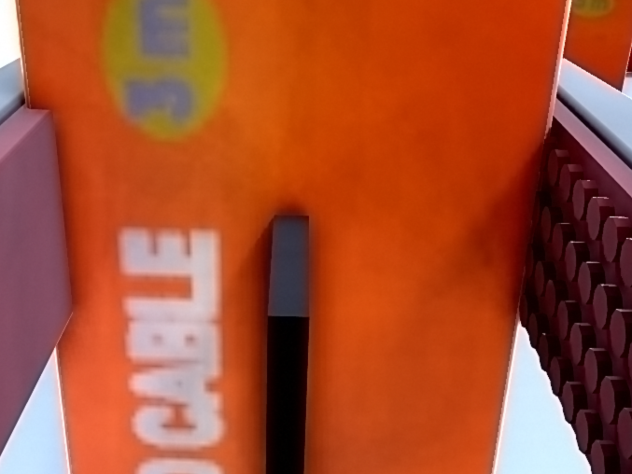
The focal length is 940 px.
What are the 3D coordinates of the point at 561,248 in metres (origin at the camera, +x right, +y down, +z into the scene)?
(0.020, 0.001, 0.077)

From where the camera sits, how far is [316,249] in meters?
0.088

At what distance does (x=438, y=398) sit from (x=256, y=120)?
0.035m

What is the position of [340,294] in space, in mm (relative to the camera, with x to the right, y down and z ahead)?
(2, 5, 91)

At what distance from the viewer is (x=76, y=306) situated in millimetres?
91

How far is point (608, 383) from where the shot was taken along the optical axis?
66 millimetres

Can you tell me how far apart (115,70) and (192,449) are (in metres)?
0.043

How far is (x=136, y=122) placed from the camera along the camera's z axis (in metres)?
0.081

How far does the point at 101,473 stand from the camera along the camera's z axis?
10.2 centimetres

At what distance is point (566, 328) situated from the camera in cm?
7.5

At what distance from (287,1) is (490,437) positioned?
0.166ft

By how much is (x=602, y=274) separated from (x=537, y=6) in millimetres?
23

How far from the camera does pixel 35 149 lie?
0.076 meters

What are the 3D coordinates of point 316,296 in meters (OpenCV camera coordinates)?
(0.000, 0.006, 0.091)

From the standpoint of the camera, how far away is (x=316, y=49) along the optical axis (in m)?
0.078

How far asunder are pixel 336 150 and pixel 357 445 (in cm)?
3.4

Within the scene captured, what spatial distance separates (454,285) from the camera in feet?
0.296

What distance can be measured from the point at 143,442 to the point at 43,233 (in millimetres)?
31
